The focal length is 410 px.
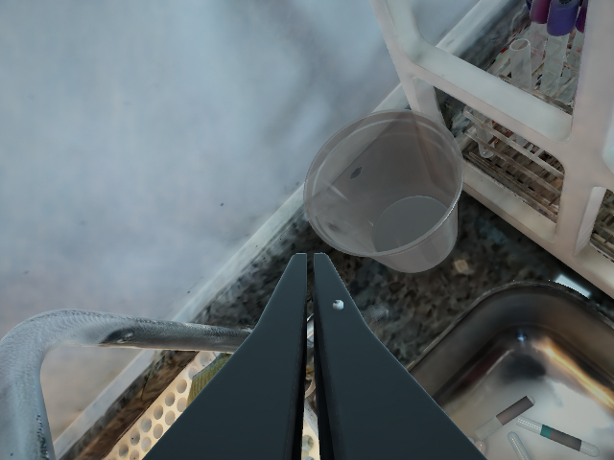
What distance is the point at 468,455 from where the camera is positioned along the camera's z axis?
43mm

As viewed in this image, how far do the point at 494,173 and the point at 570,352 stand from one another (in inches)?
9.93

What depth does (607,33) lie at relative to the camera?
0.127m

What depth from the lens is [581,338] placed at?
15.82 inches

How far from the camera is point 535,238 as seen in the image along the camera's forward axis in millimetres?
320

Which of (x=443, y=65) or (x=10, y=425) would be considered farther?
(x=443, y=65)

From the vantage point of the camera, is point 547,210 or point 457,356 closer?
point 547,210

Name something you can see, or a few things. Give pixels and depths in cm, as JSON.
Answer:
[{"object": "clear tube teal banded label", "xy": [588, 448], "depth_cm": 42.7}, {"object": "open tube", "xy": [521, 48], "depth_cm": 27.4}, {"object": "clear plastic cup", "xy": [391, 201], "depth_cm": 41.1}, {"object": "purple capped tube", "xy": [563, 11], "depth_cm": 24.8}, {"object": "clear tube brown label", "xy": [495, 423], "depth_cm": 47.0}, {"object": "white grid tube rack", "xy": [484, 125], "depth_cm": 30.1}]

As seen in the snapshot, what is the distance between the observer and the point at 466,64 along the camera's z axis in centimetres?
23.3

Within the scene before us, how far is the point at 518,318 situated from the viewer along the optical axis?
45.4 cm

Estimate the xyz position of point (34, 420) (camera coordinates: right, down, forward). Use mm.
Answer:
(-91, 64, 137)

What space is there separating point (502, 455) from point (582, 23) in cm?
44.6

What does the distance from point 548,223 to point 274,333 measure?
31.2 cm

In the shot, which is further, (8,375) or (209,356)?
(209,356)

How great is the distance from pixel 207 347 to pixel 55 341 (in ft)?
0.335

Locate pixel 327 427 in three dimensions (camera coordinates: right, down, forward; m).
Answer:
(0.004, 0.040, 0.082)

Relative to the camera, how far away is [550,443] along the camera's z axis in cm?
45.3

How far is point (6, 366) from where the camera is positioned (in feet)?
0.477
